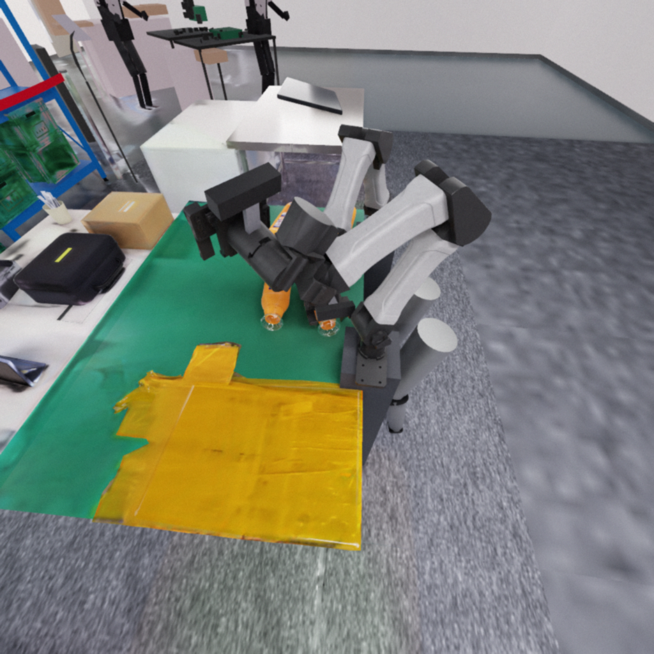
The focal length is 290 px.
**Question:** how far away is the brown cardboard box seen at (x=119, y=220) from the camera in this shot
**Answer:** 103.3 centimeters

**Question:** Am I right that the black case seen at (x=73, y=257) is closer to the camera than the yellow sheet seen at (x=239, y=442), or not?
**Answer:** No

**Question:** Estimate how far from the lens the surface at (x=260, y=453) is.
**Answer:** 64.2 centimeters

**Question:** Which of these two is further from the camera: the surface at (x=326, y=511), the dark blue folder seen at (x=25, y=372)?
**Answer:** The dark blue folder seen at (x=25, y=372)

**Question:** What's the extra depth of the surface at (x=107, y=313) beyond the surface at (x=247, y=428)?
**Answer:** 21.9 centimeters

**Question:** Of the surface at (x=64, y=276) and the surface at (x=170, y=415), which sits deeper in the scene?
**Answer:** The surface at (x=64, y=276)

